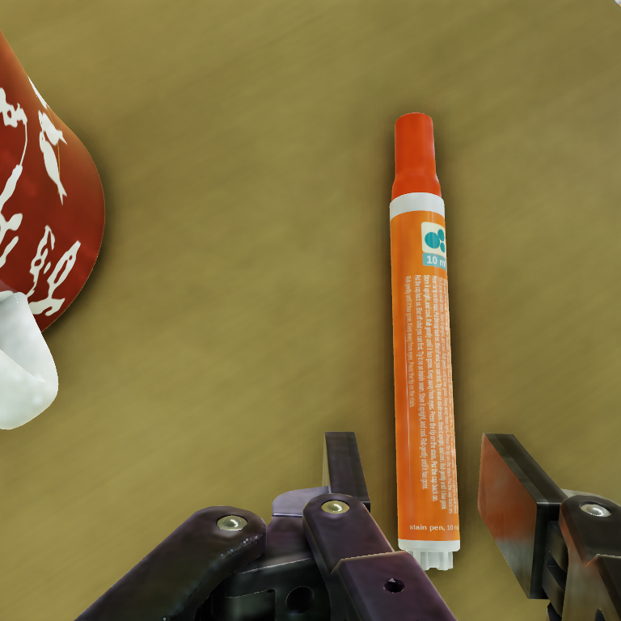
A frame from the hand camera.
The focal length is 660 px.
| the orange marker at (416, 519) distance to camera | 17.0 centimetres. |
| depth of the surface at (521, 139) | 21.9 centimetres. |
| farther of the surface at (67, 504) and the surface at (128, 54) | The surface at (128, 54). |
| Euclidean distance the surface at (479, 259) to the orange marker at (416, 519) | 8.3 centimetres. |
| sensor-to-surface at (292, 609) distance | 11.4 centimetres. |
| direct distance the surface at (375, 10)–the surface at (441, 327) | 12.2 centimetres. |
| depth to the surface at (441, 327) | 18.5 centimetres. |
